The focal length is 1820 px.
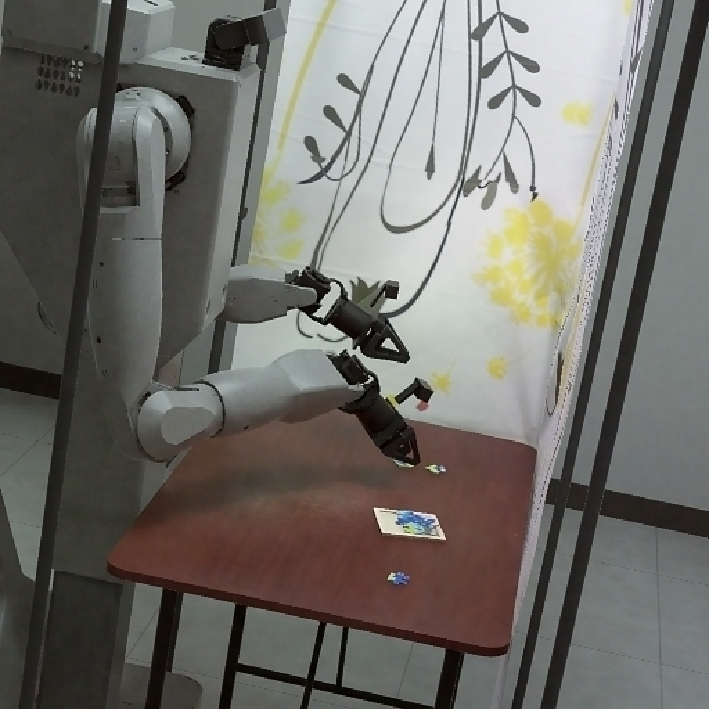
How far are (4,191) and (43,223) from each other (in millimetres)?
80

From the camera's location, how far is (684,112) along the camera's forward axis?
2.311m

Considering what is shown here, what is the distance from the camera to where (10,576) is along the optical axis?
3.183 m

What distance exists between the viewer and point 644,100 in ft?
11.244

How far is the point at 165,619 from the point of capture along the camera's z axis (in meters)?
2.778

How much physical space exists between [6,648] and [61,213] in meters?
0.764

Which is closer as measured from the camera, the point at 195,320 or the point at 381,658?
the point at 195,320

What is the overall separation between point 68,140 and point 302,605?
835mm

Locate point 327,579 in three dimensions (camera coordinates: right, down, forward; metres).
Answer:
(-0.041, 0.341, 2.758)

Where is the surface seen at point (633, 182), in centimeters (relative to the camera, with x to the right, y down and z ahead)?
(53.1, -32.8, 346.9)

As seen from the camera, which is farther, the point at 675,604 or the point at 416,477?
the point at 675,604

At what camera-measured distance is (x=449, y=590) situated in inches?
110.11

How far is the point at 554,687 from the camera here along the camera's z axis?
2532 mm

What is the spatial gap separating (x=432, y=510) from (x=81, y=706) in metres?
0.706

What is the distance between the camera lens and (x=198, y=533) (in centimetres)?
284.4

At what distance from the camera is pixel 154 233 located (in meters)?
2.735
